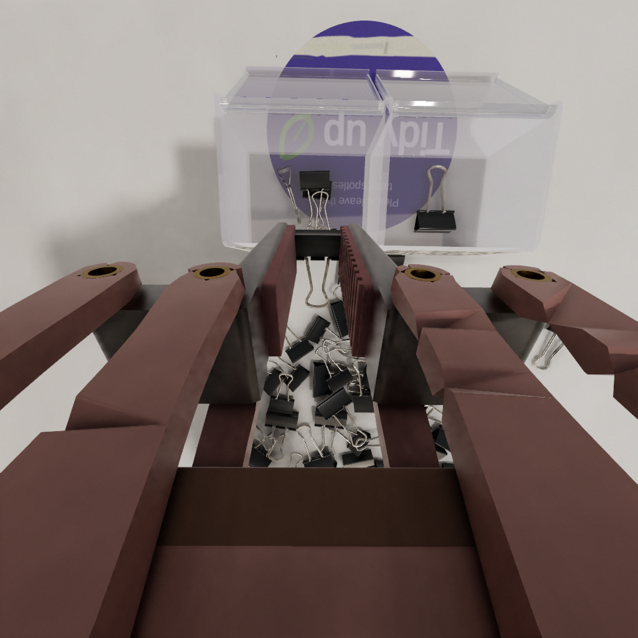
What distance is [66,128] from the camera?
0.178 m

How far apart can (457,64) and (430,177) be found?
0.070 metres

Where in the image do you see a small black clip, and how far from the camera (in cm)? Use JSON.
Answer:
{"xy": [331, 240], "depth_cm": 10.1}

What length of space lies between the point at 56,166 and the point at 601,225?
0.382 meters

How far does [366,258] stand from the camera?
68mm

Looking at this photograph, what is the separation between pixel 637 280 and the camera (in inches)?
7.86

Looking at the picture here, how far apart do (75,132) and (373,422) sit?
0.297 m

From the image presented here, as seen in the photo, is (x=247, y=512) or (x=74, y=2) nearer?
(x=247, y=512)

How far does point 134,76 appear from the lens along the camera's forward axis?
0.172m

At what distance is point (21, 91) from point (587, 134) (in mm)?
374

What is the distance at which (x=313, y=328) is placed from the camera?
196 mm

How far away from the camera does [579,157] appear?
183 millimetres

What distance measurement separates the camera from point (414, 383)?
0.052 meters

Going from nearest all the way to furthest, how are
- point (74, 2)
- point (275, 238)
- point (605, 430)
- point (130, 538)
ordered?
point (130, 538), point (275, 238), point (74, 2), point (605, 430)

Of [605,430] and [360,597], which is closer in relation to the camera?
[360,597]

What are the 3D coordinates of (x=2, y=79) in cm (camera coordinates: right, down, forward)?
(-20.3, -15.4, 17.2)

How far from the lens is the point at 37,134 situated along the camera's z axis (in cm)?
17.8

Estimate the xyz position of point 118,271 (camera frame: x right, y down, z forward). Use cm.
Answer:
(-3.4, -0.8, 4.5)
